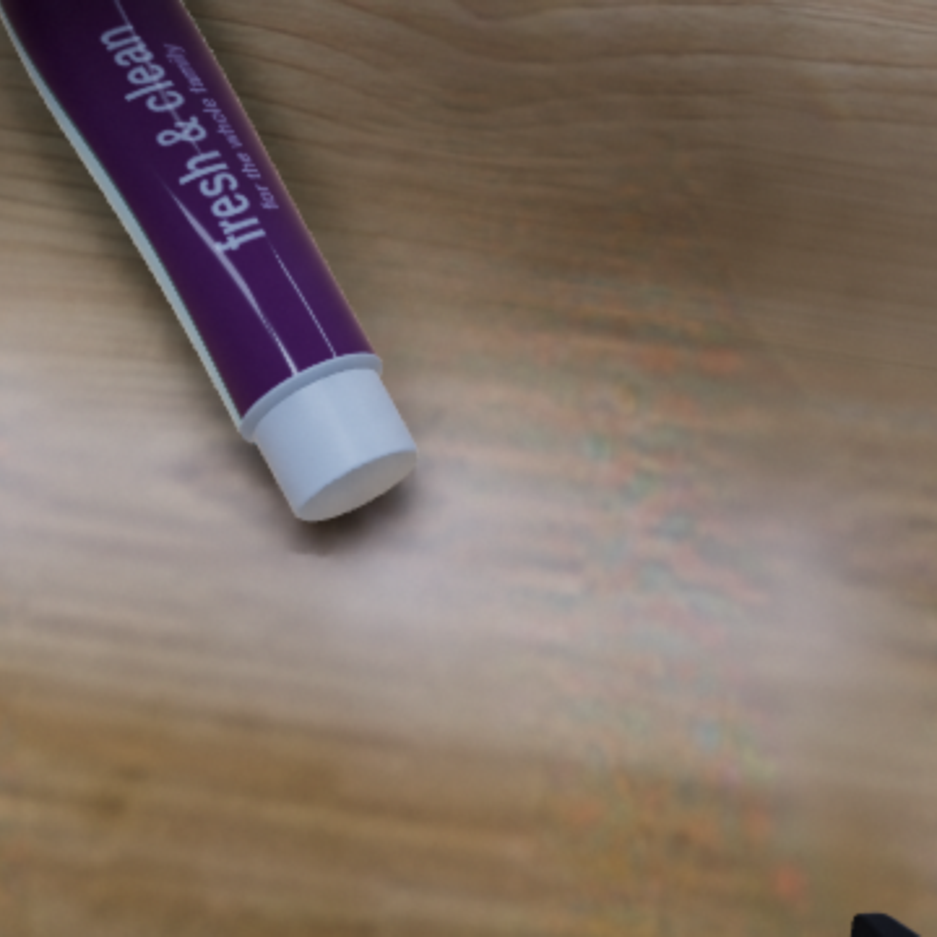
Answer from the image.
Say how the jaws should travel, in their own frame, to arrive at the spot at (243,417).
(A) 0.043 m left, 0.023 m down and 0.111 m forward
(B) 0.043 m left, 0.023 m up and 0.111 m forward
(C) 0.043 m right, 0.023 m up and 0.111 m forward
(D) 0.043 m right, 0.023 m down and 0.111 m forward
(B)
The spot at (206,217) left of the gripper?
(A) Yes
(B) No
(A)
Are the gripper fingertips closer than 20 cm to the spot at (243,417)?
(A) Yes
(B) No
(A)
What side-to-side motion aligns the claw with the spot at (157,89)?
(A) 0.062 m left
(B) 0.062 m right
(A)
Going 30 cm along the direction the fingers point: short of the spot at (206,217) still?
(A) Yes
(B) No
(B)
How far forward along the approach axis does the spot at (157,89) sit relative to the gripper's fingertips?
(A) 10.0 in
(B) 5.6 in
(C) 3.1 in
(B)
